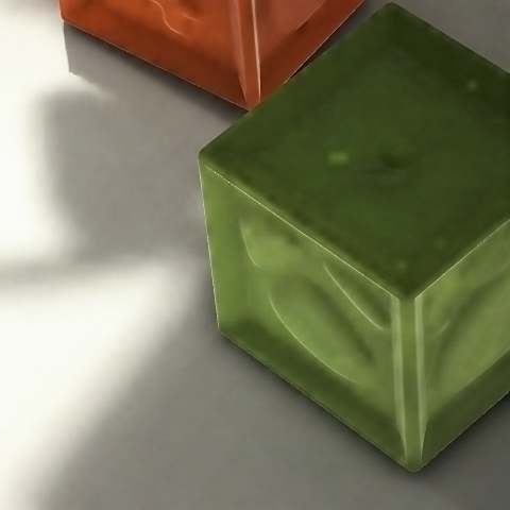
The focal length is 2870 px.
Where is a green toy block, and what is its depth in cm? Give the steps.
Position in the image: (312, 279)
Edge pixels: (353, 29), (353, 428)
Apparent span = 428 − 29 = 399 px
Actual span ≈ 7.6 cm
Depth = focal length × actual span ÷ apparent span = 2870 × 7.6 ÷ 399 = 54.7 cm
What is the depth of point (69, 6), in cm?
62.8
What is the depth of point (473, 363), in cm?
54.2
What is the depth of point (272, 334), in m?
0.561
